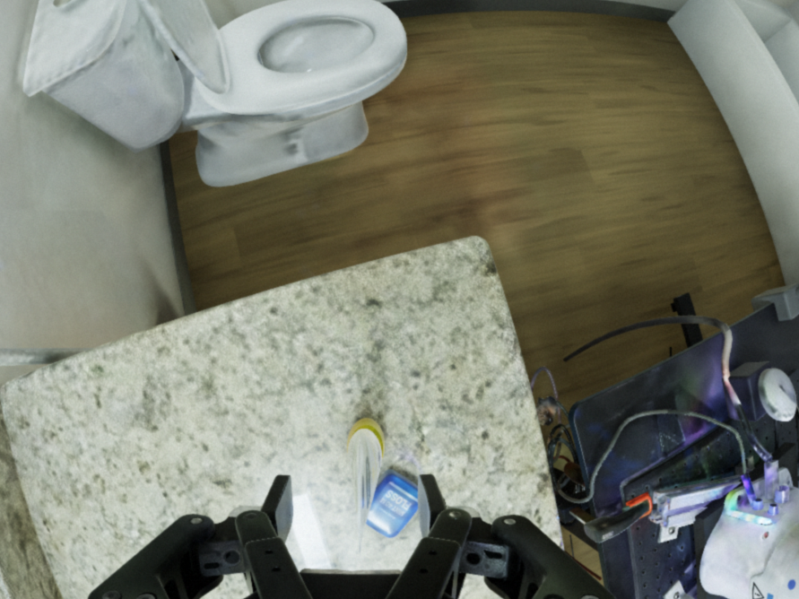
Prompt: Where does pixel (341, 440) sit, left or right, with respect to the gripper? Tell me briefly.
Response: Should be left.

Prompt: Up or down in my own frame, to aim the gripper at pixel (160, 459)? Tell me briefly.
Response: Go down.

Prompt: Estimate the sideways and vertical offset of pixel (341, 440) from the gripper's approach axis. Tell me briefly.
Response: You'd move 1.7cm left and 4.0cm down.

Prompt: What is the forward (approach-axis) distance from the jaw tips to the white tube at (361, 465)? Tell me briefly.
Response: Estimated 3.2cm.

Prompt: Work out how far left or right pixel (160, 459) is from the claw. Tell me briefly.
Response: I'd say 18.8cm left.

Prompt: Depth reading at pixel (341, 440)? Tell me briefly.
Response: The depth is 37.1cm.

